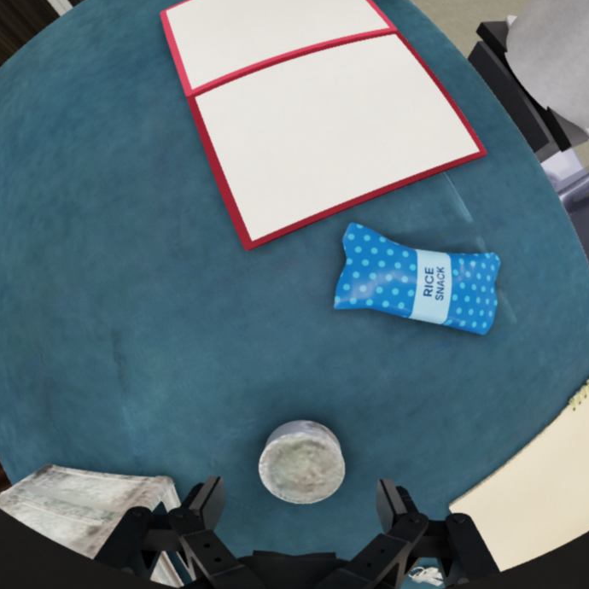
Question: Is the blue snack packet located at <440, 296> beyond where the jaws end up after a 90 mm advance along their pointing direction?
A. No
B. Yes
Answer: A

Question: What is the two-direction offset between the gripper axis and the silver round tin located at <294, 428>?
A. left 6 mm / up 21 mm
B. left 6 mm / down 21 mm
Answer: A

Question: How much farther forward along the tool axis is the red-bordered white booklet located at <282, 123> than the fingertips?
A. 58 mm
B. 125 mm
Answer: A

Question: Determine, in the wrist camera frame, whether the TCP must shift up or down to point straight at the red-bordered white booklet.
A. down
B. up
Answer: B

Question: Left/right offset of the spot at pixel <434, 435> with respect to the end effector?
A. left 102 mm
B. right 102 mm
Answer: B

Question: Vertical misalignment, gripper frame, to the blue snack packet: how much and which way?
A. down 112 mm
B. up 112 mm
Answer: B

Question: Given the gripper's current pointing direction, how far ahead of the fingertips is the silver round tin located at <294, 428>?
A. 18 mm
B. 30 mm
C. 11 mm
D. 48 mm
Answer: D

